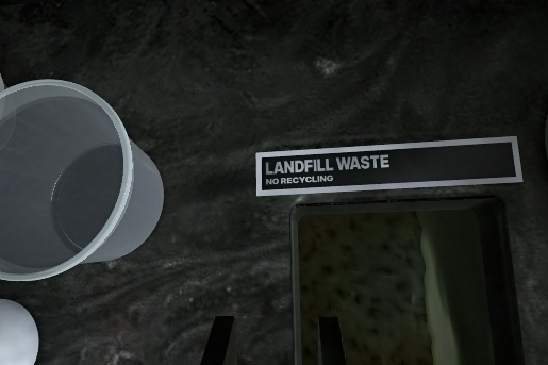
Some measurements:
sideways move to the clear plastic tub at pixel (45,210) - Left: 18 cm.
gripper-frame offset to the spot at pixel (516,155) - Right: 16 cm, up: 5 cm, forward: 14 cm.
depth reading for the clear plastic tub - 30 cm.
